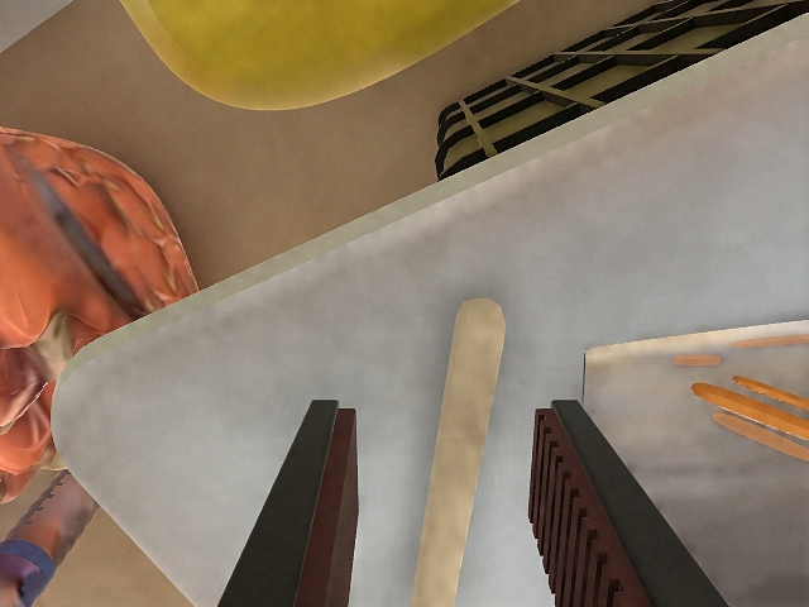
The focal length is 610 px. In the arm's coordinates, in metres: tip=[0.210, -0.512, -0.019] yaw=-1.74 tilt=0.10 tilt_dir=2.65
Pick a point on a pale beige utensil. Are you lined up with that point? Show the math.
Pale beige utensil: pixel (484, 353)
Going straight down, the gripper lands at: (443, 437)
Error right in the image: about 0.007 m
Error up in the image: about 0.018 m
Image right, in the arm's axes = (cos(yaw), sin(yaw)) = (cos(-1.74), sin(-1.74)) = (-0.168, -0.986)
Image up, in the arm's axes = (-sin(yaw), cos(yaw)) = (0.986, -0.168)
Move = error right * image right + error up * image up = 0.007 * (-0.168, -0.986) + 0.018 * (0.986, -0.168) = (0.017, -0.010) m
New position = tip + move = (0.210, -0.512) + (0.017, -0.010) = (0.227, -0.522) m
Length of the move = sqrt(0.017^2 + (-0.010)^2) = 0.01972 m
Lined up (within 0.02 m)? 0.01972 < 0.02, so yes
